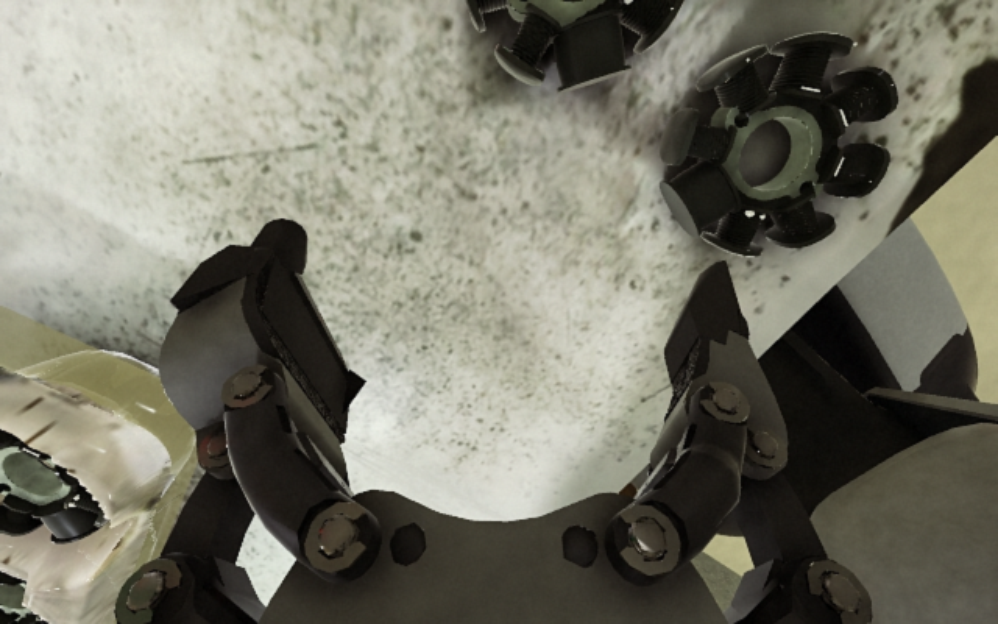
Going 9cm along the direction the fingers point: short of the surface at (278,5) still? (yes/no)
yes
Which is closer to the gripper's jaws: the black hub at (817,152), or the surface at (35,159)?
the black hub at (817,152)
How far does the arm still need to advance before the fingertips are even with the surface at (677,290)?
about 5.5cm
Is the surface at (677,290) to your left, gripper-wise? (yes/no)
no
Give the horizontal offset in the image from the fingertips to the surface at (278,5).
9.6cm left
